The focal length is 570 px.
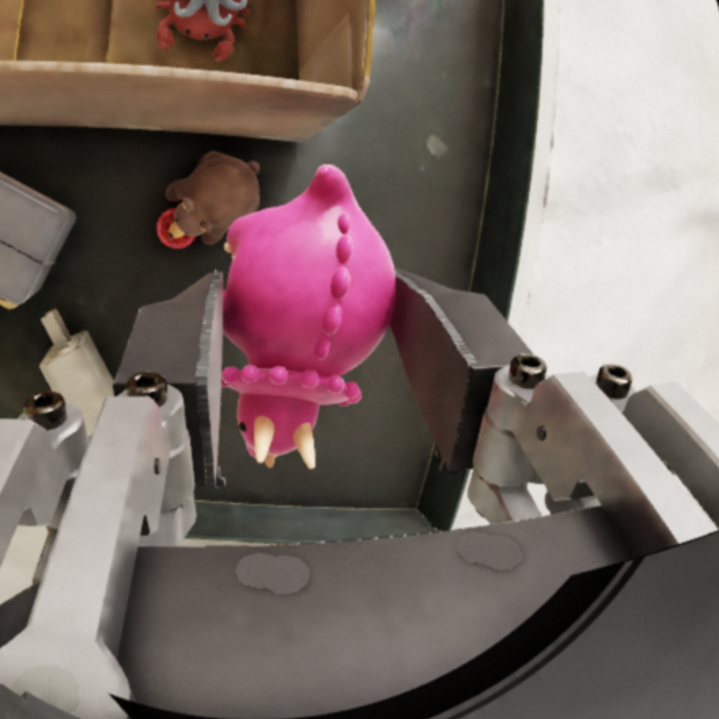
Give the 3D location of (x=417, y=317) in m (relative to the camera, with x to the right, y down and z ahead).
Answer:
(0.011, -0.008, 0.109)

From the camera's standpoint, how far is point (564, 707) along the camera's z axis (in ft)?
0.049

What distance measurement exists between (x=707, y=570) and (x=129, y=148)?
23.2 cm

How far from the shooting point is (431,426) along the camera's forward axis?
0.103 m

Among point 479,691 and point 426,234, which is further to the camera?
point 426,234

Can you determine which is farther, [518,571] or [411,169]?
[411,169]

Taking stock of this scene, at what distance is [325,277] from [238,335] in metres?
0.024

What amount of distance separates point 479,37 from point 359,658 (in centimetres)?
28.6

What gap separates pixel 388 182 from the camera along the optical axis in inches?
9.80

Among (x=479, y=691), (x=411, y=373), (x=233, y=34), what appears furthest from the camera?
(x=233, y=34)

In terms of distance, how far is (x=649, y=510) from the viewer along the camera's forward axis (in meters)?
0.048

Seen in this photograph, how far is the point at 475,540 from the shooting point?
0.171 feet

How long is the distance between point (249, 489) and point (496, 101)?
0.740 ft

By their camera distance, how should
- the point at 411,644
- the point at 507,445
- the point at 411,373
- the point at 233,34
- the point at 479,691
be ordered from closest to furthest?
1. the point at 479,691
2. the point at 411,644
3. the point at 507,445
4. the point at 411,373
5. the point at 233,34

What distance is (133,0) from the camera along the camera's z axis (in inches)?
6.88

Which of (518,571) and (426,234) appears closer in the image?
(518,571)

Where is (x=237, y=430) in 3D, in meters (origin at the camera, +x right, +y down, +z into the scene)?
(-0.054, 0.032, 0.249)

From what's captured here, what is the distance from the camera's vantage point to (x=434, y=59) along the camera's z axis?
0.801 feet

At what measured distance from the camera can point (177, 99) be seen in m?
0.147

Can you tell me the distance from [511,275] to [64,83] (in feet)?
0.644

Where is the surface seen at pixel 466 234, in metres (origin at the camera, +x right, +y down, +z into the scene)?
(0.054, -0.060, 0.271)

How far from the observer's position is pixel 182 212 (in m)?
0.195

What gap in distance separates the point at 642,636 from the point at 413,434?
27.3cm
